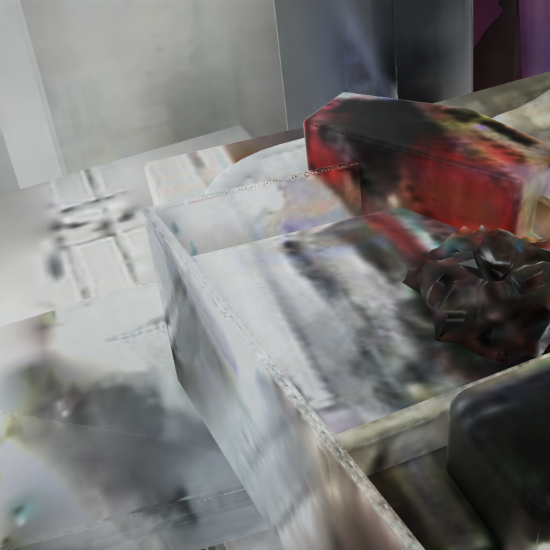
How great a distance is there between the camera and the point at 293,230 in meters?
0.38

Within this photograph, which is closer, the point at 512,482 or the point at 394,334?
the point at 512,482

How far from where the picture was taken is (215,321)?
0.30 metres

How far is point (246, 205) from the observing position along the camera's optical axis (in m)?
0.36

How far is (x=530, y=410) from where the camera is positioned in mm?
226

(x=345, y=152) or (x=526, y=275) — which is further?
(x=345, y=152)

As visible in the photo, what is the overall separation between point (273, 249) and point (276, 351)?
63 mm

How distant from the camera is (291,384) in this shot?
258 mm

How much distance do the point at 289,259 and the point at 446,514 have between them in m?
0.13

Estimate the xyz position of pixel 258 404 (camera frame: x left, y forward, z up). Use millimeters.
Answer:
(5, 285, -38)

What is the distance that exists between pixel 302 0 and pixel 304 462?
555 mm

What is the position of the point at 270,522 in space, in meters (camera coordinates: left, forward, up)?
(0.002, 0.320, -0.082)

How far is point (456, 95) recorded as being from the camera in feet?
2.13

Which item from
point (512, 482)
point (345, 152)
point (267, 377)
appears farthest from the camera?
point (345, 152)

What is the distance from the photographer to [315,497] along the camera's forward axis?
0.854 feet

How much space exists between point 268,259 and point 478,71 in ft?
1.38

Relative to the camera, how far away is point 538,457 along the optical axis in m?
0.21

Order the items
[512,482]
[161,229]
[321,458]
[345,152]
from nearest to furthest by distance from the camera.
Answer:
[512,482] < [321,458] < [161,229] < [345,152]

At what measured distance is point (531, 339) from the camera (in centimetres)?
28.9

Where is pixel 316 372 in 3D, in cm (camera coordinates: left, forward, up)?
(-1.2, 28.5, -2.9)

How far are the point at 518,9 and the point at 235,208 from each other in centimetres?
35.1

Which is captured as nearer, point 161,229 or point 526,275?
point 526,275

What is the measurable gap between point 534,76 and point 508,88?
0.02m
